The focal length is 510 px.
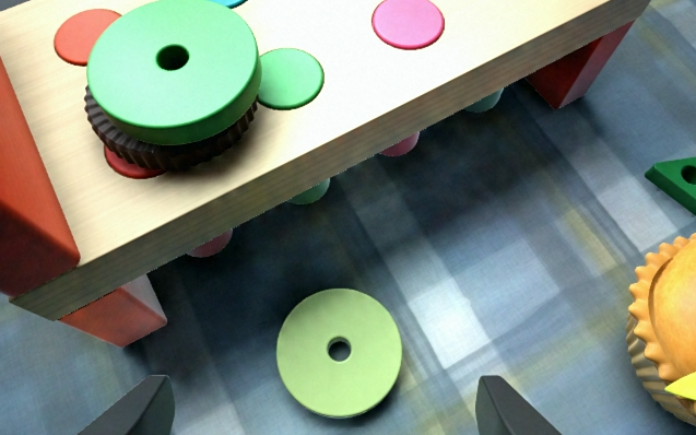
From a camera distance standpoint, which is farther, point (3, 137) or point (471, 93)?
point (471, 93)

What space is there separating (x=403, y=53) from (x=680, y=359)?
0.117 metres

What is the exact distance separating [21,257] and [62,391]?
8.6 centimetres

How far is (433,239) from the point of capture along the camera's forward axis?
0.648 ft

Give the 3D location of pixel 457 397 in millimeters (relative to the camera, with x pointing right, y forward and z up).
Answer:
(37, 173, -61)

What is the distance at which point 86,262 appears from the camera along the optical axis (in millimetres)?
124

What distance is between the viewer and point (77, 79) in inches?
5.78

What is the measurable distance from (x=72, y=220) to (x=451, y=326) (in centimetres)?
12.6

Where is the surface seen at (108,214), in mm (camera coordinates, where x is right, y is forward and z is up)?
(-61, 129, 1)

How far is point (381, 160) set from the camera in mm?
213

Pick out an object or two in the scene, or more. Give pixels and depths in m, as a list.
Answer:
- dark round disc (173, 154): 0.126 m

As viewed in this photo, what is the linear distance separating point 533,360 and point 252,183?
0.383 feet

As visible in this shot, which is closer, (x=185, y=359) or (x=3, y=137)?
(x=3, y=137)

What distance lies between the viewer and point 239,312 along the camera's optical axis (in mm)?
185

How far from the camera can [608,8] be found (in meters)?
0.164

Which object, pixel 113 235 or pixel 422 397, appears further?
pixel 422 397

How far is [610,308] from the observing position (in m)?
0.186

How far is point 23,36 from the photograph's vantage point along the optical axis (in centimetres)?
15.3
